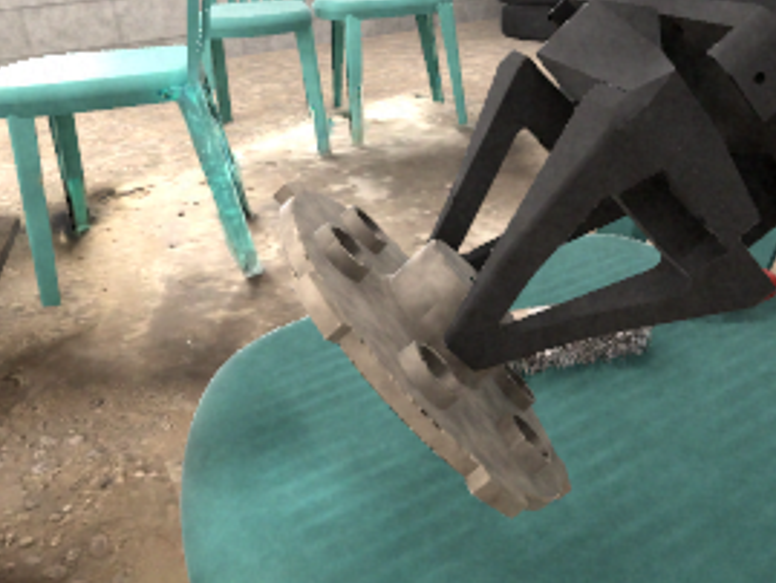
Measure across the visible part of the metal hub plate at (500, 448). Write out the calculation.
Real size ≈ 12.7 cm
Edges: (287, 181), (570, 488)
Apparent size = √((570 - 287)² + (488 - 181)²) = 418 px
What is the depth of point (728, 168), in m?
0.15
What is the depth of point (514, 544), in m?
0.28
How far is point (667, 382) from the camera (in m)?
0.37
